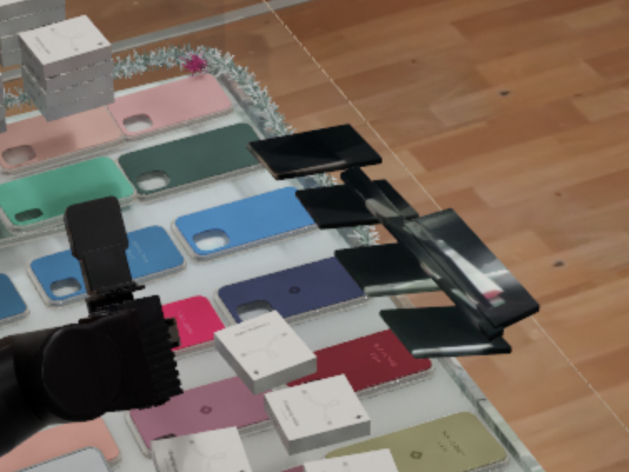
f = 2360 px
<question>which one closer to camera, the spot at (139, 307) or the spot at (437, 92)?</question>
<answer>spot at (139, 307)</answer>
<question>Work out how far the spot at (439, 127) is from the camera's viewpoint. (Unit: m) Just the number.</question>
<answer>4.22</answer>
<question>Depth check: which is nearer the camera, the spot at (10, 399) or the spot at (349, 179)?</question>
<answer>spot at (10, 399)</answer>
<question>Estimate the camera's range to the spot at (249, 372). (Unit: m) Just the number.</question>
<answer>2.21</answer>
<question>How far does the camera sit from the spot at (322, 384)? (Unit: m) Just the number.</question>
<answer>2.20</answer>
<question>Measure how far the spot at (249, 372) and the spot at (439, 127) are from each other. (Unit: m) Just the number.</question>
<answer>2.06</answer>
